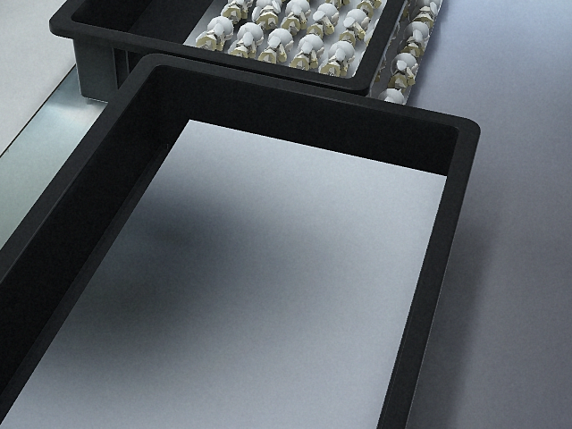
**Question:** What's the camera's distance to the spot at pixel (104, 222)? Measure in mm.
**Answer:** The camera's distance to the spot at pixel (104, 222) comes out to 932mm.

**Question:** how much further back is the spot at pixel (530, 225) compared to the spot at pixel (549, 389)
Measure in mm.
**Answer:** Along the optical axis, the spot at pixel (530, 225) lies beyond the spot at pixel (549, 389) by 147mm.

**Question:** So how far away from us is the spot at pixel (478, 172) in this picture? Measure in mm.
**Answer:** The range from the camera to the spot at pixel (478, 172) is 1043mm.

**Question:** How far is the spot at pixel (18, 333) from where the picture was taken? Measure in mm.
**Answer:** The z-distance from the camera to the spot at pixel (18, 333) is 805mm.

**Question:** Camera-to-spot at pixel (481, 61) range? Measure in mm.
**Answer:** Judging by eye, the spot at pixel (481, 61) is 1195mm from the camera.

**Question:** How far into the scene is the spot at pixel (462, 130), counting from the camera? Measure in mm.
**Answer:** In camera coordinates, the spot at pixel (462, 130) has a depth of 934mm.

